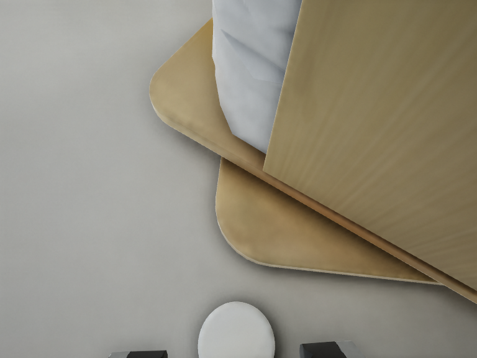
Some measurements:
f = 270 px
Query: How far is it from the fingertips to point (199,352)? Answer in centimeters. Tell me briefly.
Result: Estimated at 2.5 cm.
Query: How far is it from the fingertips to point (331,239)? Answer in centimeters. Tell me briefly.
Result: Estimated at 6.3 cm.
Query: How far is it from the fingertips to point (110,314)? Answer in centimeters. Tell me briefly.
Result: Estimated at 6.1 cm.
